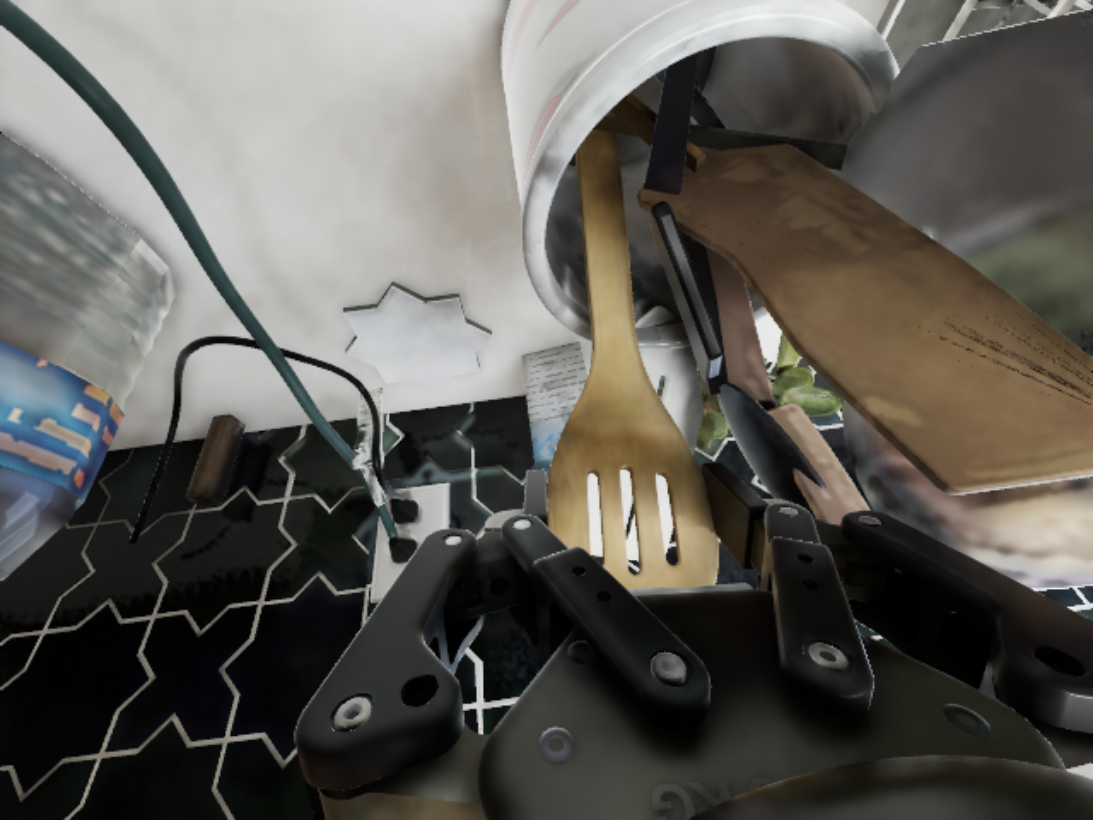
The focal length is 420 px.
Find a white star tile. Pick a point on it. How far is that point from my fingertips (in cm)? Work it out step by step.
Where the fingertips would meet: at (621, 484), depth ≈ 16.8 cm
White star tile: at (446, 342), depth ≈ 43.0 cm
Ahead = object depth - fingertip depth = 43.0 - 16.8 = 26.2 cm
Right of the fingertips ≈ -13.1 cm
Down from the fingertips ≈ -9.8 cm
Total distance = √(ahead² + right² + down²) = √(26.2² + (-13.1)² + (-9.8)²) = 30.9 cm
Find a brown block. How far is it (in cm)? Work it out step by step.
Position in the image: (212, 472)
Opposite edges: (201, 505), (232, 415)
Span in the image = √((232 - 201)² + (505 - 415)²) = 95 px
Real span ≈ 10.5 cm
Distance from the camera = focal length · real span / span in the image = 420 · 10.5 / 95 = 46.4 cm
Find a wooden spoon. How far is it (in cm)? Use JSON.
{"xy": [615, 439], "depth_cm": 16.6}
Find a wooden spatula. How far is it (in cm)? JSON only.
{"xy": [967, 349], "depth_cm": 10.8}
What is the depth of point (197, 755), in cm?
35.2
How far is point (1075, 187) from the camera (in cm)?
9.4
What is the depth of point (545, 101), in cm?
15.1
